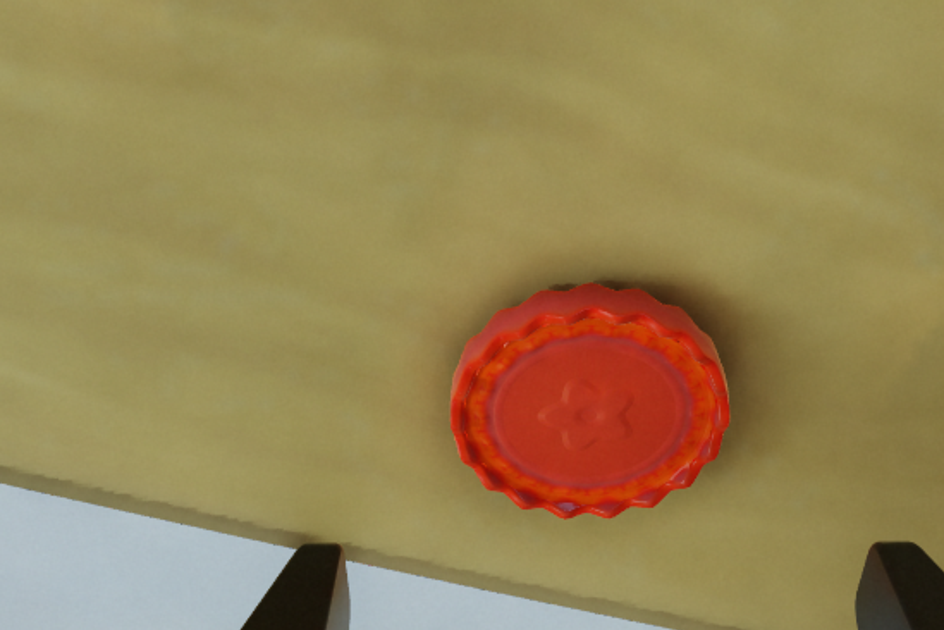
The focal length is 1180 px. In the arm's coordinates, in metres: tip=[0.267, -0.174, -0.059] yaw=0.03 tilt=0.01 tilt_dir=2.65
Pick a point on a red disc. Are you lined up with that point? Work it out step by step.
Red disc: at (563, 444)
Where the gripper would land: (591, 417)
Offset right in the image ≈ -0.003 m
Offset up in the image ≈ -0.004 m
Image right, in the arm's axes = (cos(yaw), sin(yaw)) = (cos(0.03), sin(0.03)) = (1.000, 0.030)
Image up, in the arm's axes = (-sin(yaw), cos(yaw)) = (-0.030, 1.000)
Move = offset right × image right + offset up × image up = -0.003 × (1.000, 0.030) + (-0.004) × (-0.030, 1.000) = (-0.003, -0.004) m
New position = tip + move = (0.267, -0.174) + (-0.003, -0.004) = (0.264, -0.178) m
Length of the move = √((-0.003)² + (-0.004)²) = 0.005 m
Lined up (within 0.02 m)? 0.005 < 0.02, so yes
